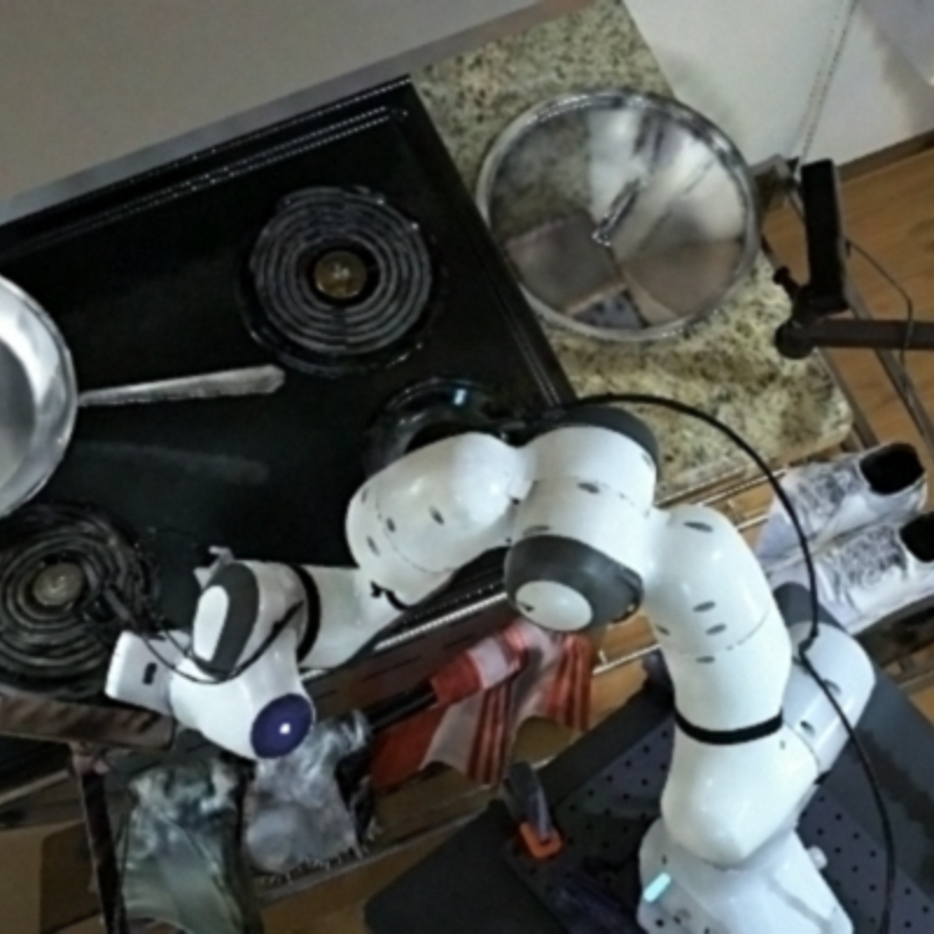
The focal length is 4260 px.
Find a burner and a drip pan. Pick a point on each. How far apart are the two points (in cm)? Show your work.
Burner: pixel (59, 580), depth ~ 426.2 cm
Drip pan: pixel (470, 402), depth ~ 445.1 cm
Offset in the image plane ~ 45.4 cm
Depth offset = 445.1 - 426.2 = 18.9 cm
Total distance = sqrt(offset in the image plane**2 + depth offset**2) = sqrt(45.4**2 + 18.9**2) = 49.2 cm
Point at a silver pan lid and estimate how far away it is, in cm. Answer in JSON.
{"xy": [619, 229], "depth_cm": 457.4}
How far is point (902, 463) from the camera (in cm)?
506.1
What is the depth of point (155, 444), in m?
4.390
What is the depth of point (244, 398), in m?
4.419
